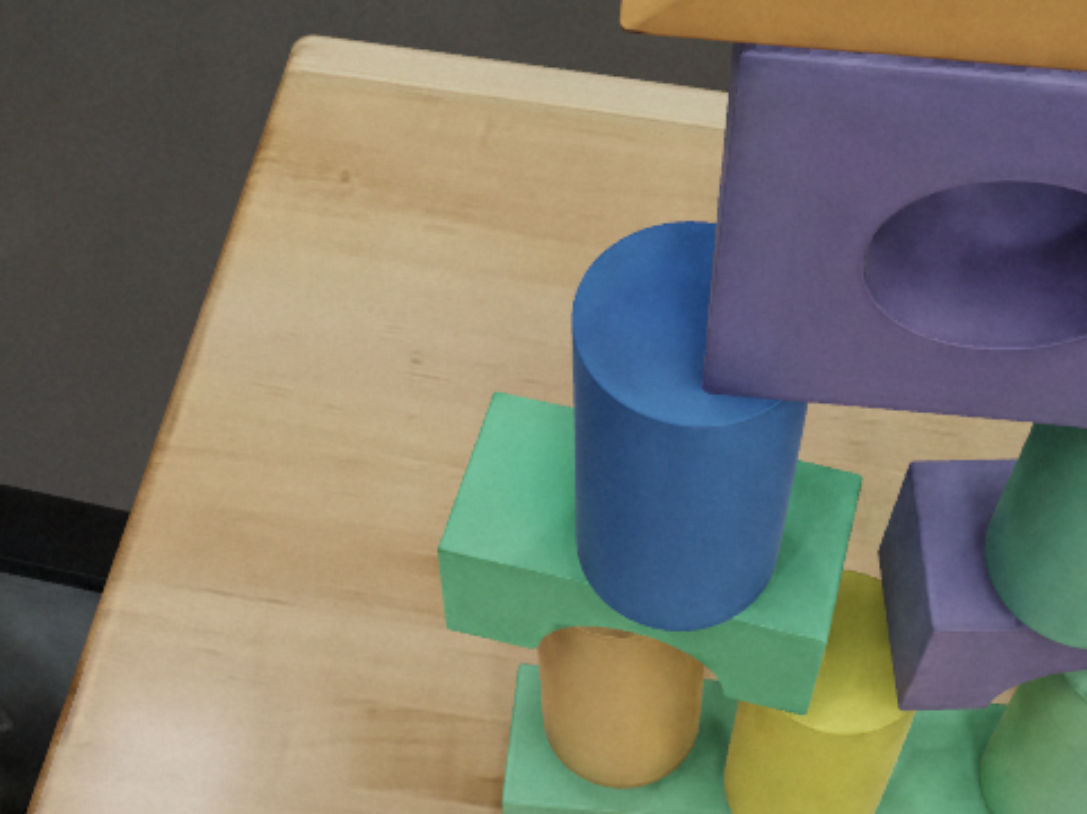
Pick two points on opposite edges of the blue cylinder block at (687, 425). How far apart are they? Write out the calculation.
Actual size ~ 3.7 cm
Edge pixels: (575, 428), (804, 423)
Size in the image = sqrt((804 - 575)**2 + (428 - 423)**2) = 229 px
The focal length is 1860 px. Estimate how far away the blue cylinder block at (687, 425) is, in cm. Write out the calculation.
Depth = focal length * actual size / size in the image = 1860 * 3.7 / 229 = 30.1 cm
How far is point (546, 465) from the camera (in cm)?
35.7
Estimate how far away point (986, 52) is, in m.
0.21
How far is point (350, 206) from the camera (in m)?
0.63
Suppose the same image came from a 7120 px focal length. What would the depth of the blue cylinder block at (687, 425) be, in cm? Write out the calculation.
Depth = focal length * actual size / size in the image = 7120 * 3.7 / 229 = 115.0 cm
